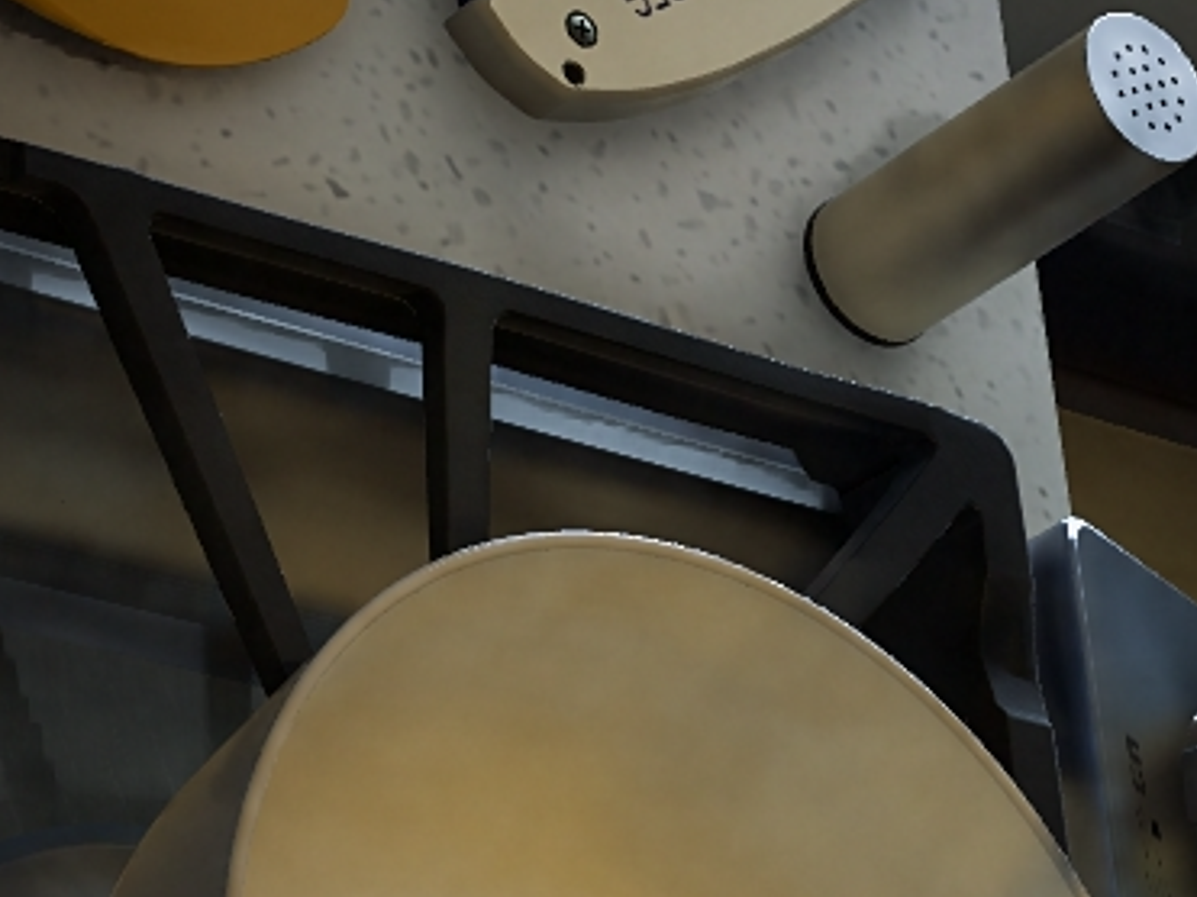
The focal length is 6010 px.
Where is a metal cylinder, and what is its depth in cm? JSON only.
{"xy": [1076, 127], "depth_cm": 106.7}
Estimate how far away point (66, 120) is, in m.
1.002
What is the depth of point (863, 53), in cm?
115.1
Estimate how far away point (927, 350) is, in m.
1.129
